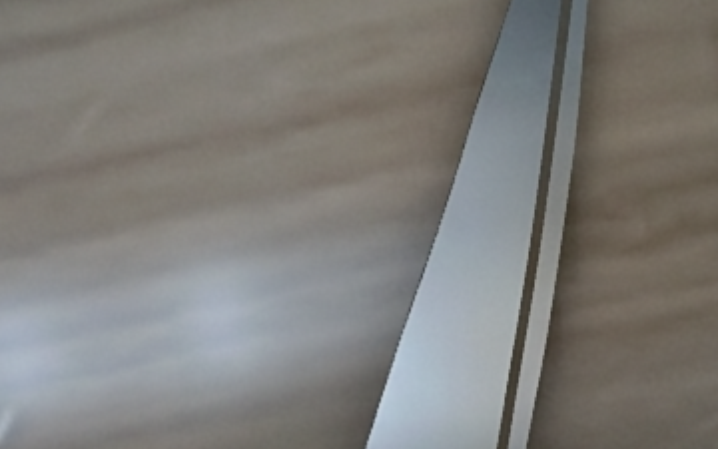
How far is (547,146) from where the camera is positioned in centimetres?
8.6

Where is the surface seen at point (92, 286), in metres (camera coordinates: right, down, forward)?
(-0.030, 0.007, 0.095)

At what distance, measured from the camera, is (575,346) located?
3.76 inches

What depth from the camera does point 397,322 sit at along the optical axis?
0.095 meters

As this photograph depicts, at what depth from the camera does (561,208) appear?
87 mm

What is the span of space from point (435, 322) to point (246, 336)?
0.89 inches

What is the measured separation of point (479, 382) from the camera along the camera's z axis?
0.287 feet

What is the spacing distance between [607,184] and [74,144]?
0.193 ft

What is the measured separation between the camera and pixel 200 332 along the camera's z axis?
0.313 feet

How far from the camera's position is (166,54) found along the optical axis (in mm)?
92

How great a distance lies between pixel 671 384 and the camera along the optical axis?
9.6 cm

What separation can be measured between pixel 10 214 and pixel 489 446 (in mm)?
59

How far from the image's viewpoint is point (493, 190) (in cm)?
8.6

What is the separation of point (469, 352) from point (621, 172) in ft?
0.087

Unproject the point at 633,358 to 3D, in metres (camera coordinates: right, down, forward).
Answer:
(0.032, 0.016, 0.096)

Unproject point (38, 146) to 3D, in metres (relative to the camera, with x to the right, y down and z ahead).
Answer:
(-0.035, -0.008, 0.093)
